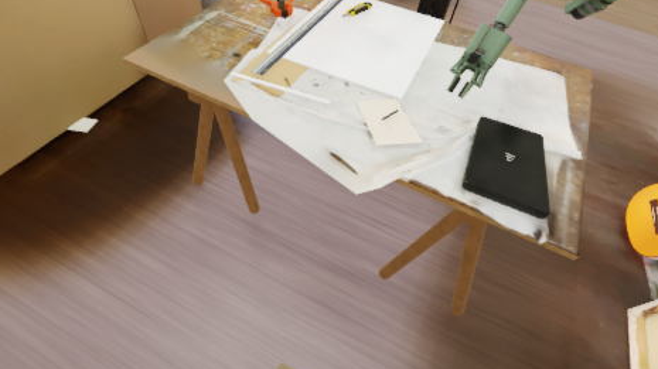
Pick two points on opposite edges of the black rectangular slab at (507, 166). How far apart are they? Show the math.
Physical span ≈ 22.2 cm
Opposite edges: (469, 154), (547, 179)
Apparent span = √((547 - 469)² + (179 - 154)²) = 82 px
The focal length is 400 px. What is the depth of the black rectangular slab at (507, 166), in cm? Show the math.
Depth = focal length · physical span / apparent span = 400 · 22.2 / 82 = 108.3 cm
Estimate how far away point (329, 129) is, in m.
1.220
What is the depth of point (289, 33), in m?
1.548
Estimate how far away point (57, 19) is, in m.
1.885
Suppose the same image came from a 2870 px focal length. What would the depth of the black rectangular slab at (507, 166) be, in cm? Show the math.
Depth = focal length · physical span / apparent span = 2870 · 22.2 / 82 = 777.0 cm
